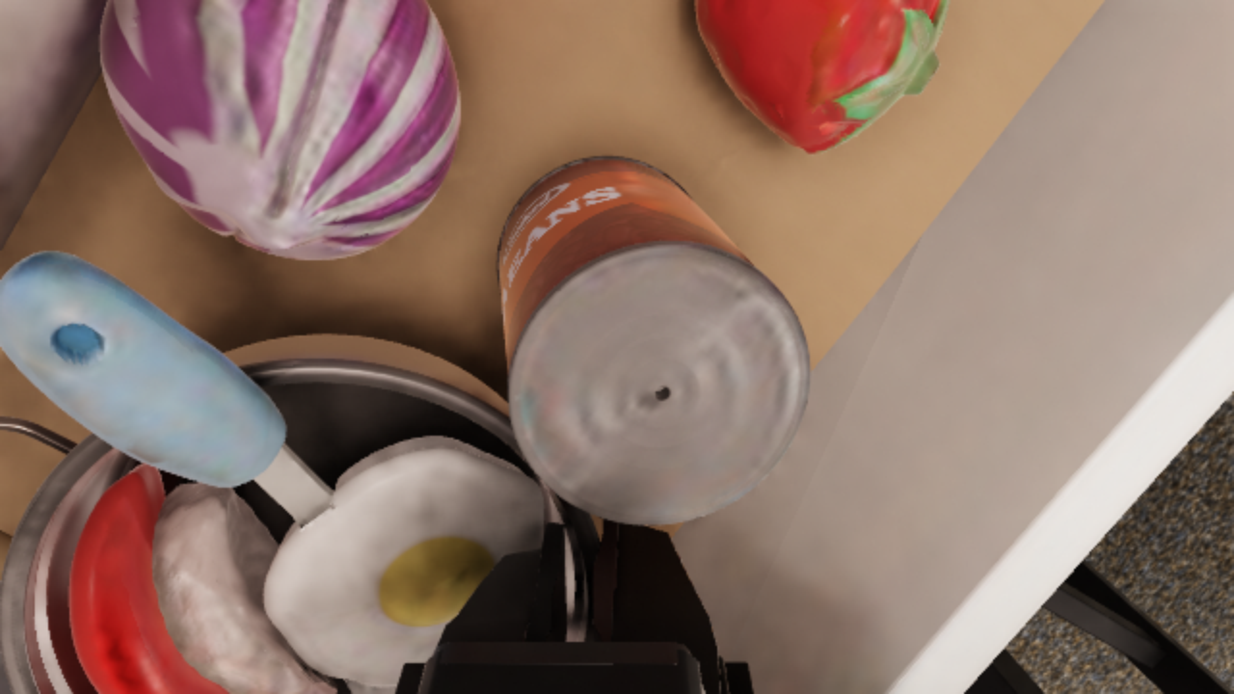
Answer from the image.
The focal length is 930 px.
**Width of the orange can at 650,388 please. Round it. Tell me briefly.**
The orange can at 650,388 is roughly 4 cm across.

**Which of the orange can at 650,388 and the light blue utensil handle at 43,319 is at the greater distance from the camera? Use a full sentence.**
Given the orange can at 650,388 and the light blue utensil handle at 43,319, the farther one from the lens is the orange can.

